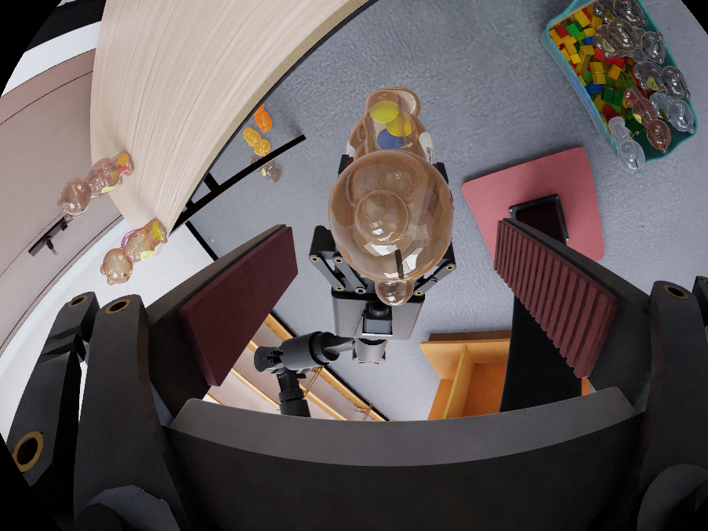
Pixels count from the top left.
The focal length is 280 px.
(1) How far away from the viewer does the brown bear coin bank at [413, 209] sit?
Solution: 4.9 in
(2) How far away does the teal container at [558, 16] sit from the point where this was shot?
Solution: 12.0 in
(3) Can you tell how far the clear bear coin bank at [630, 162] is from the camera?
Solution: 14.8 in
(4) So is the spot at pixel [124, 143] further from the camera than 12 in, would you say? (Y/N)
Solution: Y
